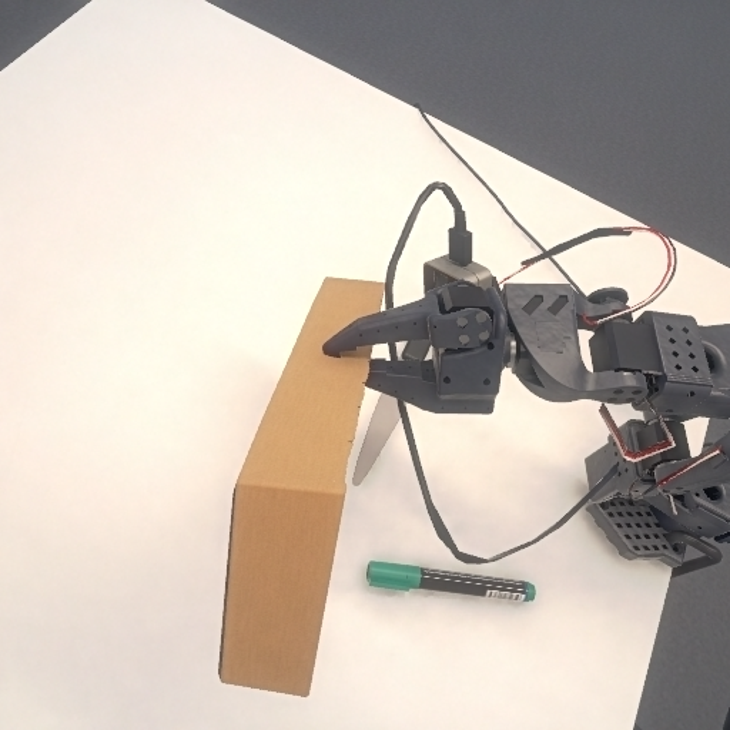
* **sensor-to-brown box at (283, 649) distance:** 0.305 m.
* **direct distance the marker at (518, 586)–pixel (114, 260):** 0.453 m.
* **line length the knife at (388, 418) to pixel (186, 310):** 0.208 m.
* **spatial distance pixel (90, 194) to the brown box at (283, 649):** 0.508 m.
* **farther object (pixel (114, 260) | the marker at (518, 586)):** Pixel (114, 260).
* **measured depth of pixel (186, 310):** 0.616 m.
